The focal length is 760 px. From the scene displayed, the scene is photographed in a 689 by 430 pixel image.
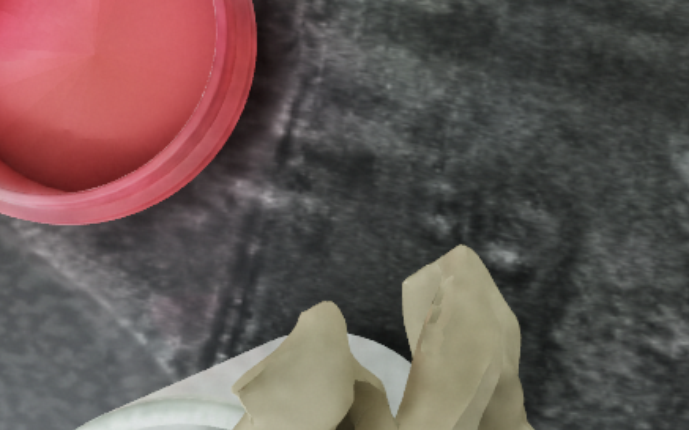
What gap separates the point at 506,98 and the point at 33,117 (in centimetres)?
13.8

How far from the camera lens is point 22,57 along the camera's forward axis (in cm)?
23.2

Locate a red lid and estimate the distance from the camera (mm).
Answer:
(103,84), 229 mm

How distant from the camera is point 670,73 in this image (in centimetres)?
21.6

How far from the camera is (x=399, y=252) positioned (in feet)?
0.737

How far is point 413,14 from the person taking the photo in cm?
22.5

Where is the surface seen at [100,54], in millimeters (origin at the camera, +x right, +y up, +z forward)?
(-69, 47, 229)

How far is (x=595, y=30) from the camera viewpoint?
219mm

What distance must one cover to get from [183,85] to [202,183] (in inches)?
1.14

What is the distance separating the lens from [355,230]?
226mm

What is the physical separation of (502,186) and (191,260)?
9.5 centimetres

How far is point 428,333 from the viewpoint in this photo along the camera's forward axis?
10.5 centimetres

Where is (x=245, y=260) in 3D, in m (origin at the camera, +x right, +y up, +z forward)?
(-0.028, -0.013, 0.230)

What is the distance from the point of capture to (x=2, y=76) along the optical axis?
233mm
